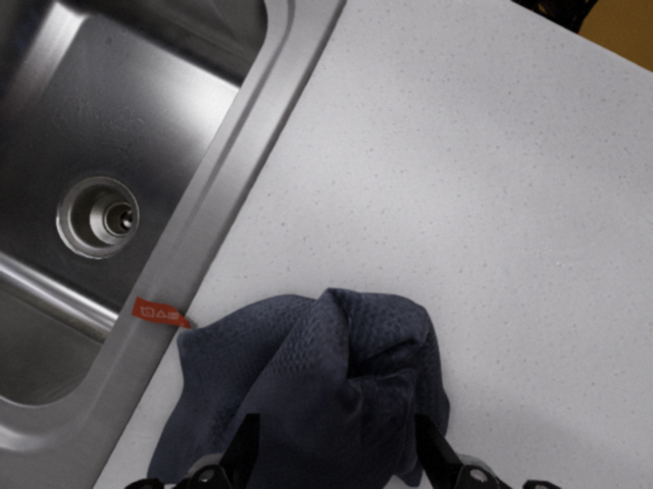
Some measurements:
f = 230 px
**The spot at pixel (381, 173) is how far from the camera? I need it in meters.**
Approximately 0.192 metres

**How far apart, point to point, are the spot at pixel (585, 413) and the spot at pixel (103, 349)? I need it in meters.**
Approximately 0.402 metres

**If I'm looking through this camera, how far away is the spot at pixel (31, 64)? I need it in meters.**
Approximately 0.312 metres

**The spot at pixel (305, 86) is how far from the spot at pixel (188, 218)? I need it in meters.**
Approximately 0.149 metres

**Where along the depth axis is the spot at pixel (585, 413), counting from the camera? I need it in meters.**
Approximately 0.189 metres

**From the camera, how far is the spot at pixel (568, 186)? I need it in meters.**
Approximately 0.191 metres

